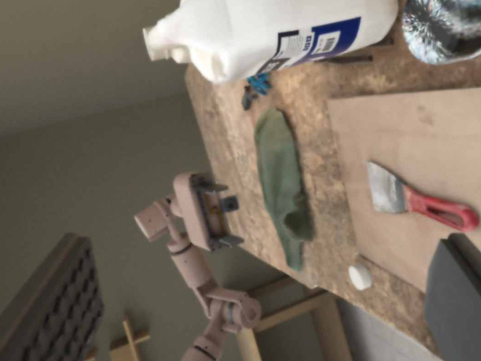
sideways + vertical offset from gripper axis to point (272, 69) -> 2.1 centimeters to the right; 4.2 centimeters down.
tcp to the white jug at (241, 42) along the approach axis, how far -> Roughly 34.1 centimeters.
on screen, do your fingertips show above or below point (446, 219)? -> Below.
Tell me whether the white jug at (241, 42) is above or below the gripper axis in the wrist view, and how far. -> 0.6 centimeters up.
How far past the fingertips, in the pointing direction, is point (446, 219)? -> Roughly 32.2 centimeters.
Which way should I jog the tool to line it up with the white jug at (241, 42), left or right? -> Left.
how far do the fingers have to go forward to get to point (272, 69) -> Roughly 44.0 centimeters.
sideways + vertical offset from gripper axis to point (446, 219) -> 22.3 centimeters to the right; 19.2 centimeters down.
